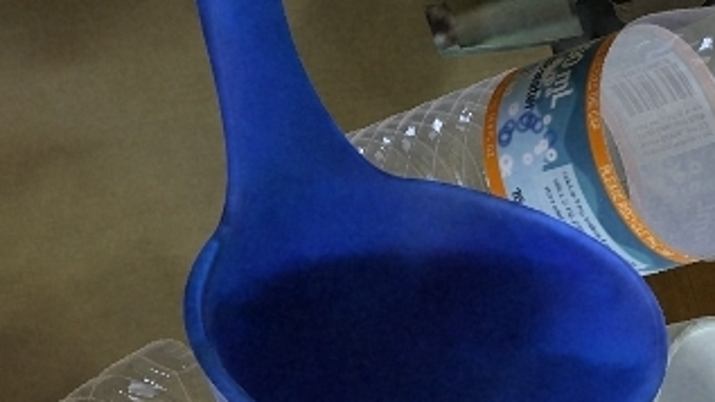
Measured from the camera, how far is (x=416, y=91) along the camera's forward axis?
1.753 ft

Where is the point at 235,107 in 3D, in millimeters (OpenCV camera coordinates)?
(-21, -16, 268)

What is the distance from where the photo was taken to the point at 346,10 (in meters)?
0.521

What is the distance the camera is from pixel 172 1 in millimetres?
472

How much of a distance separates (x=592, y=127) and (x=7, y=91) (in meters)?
0.160

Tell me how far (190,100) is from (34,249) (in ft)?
0.238

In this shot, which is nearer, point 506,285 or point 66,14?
point 506,285

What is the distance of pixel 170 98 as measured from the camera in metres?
0.463

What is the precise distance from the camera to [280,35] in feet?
0.910

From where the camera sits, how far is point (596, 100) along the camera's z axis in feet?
1.230

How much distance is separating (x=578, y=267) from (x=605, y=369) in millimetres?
24

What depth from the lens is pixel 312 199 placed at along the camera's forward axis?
27.7cm

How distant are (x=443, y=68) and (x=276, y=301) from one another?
282 mm

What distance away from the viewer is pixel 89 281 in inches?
16.91

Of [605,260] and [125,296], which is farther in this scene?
[125,296]

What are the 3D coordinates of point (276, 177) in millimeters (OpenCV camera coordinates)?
(-14, -4, 272)

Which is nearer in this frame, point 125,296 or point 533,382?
point 533,382

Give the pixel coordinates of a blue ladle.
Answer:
(301, 285)
